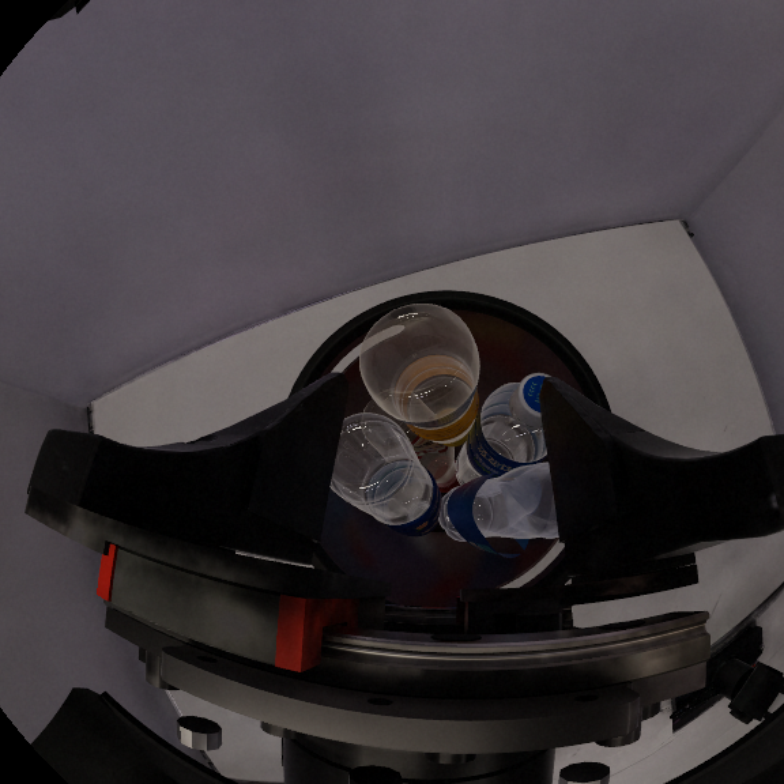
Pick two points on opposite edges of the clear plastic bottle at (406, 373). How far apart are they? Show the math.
Actual size ≈ 6.4 cm
Endpoints: (360, 373), (479, 373)
Size in the image = 479 - 360 = 119 px
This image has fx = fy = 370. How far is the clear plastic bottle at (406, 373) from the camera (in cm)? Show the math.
Distance from the camera = focal length * actual size / size in the image = 370 * 6.4 / 119 = 19.9 cm
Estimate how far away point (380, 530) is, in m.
0.325
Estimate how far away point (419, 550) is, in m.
0.324
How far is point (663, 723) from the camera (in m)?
0.330
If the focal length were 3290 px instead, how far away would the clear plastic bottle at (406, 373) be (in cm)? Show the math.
Distance from the camera = focal length * actual size / size in the image = 3290 * 6.4 / 119 = 176.9 cm
